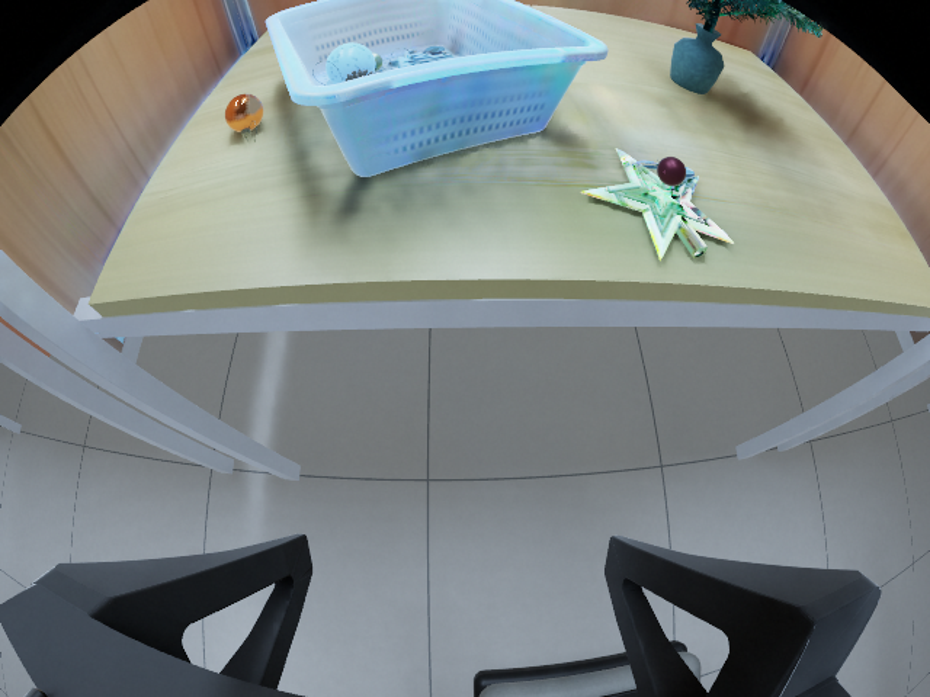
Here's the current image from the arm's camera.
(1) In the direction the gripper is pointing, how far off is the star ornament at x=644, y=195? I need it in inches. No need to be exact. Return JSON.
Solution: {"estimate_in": 9}
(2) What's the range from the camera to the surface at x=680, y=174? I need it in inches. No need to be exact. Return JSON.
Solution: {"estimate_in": 12}
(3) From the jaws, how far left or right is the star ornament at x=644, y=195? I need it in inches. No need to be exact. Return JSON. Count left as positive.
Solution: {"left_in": -6}
